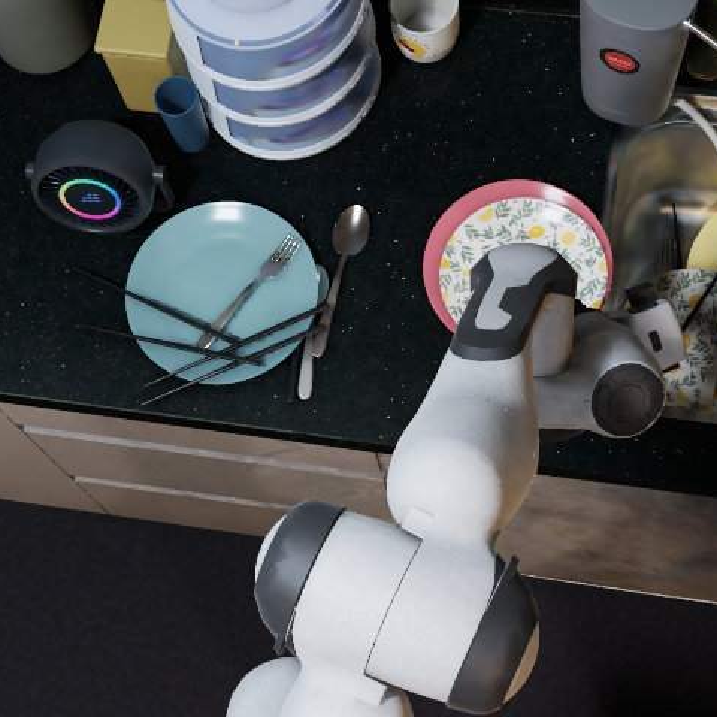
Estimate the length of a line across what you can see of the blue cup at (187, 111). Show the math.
True span ≈ 4.9 cm
Endpoints: (165, 123), (201, 105)
Span in pixels = √((201 - 165)² + (123 - 105)²) = 40 px
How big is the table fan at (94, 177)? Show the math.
True span ≈ 15.1 cm
Endpoints: (38, 205), (149, 152)
Span in pixels = √((149 - 38)² + (205 - 152)²) = 123 px
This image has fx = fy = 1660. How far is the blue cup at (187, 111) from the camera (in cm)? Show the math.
Distance from the camera = focal length · true span / span in pixels = 1660 · 4.9 / 40 = 203.4 cm
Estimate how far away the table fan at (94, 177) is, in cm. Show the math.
Distance from the camera = focal length · true span / span in pixels = 1660 · 15.1 / 123 = 203.8 cm
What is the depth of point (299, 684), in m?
1.261
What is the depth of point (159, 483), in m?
2.450
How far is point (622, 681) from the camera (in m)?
2.667
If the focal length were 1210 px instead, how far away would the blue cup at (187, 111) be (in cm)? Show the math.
Distance from the camera = focal length · true span / span in pixels = 1210 · 4.9 / 40 = 148.2 cm
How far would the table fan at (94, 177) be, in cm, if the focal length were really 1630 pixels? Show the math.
Distance from the camera = focal length · true span / span in pixels = 1630 · 15.1 / 123 = 200.1 cm
